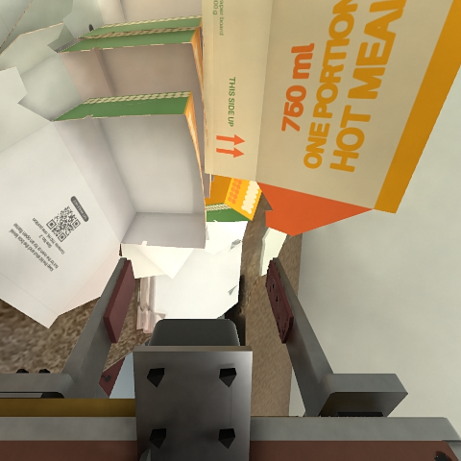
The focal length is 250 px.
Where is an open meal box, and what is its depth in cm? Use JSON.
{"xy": [33, 176], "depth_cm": 20.7}
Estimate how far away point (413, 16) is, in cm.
14.9
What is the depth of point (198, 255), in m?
0.552
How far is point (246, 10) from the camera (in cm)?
19.5
